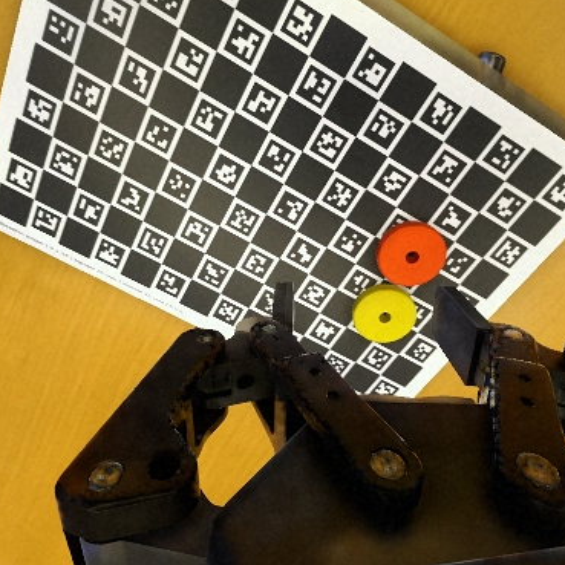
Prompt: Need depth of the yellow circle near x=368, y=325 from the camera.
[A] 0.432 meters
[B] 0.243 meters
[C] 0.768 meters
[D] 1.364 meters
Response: [B] 0.243 meters

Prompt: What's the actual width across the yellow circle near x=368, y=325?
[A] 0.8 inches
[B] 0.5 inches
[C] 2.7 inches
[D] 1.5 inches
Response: [D] 1.5 inches

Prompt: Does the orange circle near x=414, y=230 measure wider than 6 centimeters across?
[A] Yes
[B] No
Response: [B] No

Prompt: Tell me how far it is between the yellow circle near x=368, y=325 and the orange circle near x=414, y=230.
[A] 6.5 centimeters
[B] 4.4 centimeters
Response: [A] 6.5 centimeters

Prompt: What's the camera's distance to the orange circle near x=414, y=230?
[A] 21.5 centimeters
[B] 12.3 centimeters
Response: [A] 21.5 centimeters

